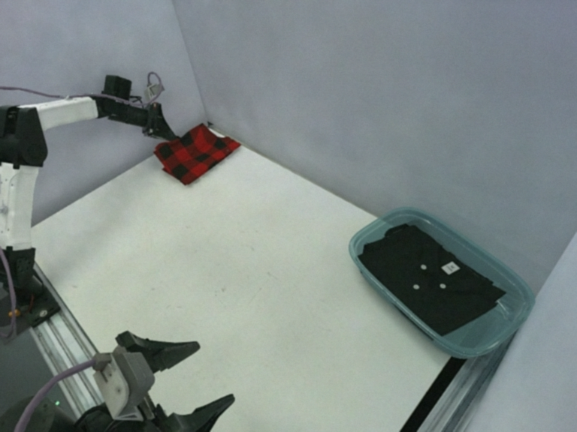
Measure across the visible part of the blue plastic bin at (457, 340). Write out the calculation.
Real size ≈ 35.6 cm
Edge pixels: (377, 218), (506, 338)
Size in pixels = √((506 − 377)² + (338 − 218)²) = 176 px
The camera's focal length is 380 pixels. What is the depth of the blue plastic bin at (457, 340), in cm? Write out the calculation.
Depth = focal length × real size / size in pixels = 380 × 35.6 / 176 = 76.9 cm
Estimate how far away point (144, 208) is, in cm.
114.8
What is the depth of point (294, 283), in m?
0.899
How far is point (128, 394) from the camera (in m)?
0.375
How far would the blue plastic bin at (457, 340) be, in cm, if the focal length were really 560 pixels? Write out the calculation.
Depth = focal length × real size / size in pixels = 560 × 35.6 / 176 = 113.3 cm
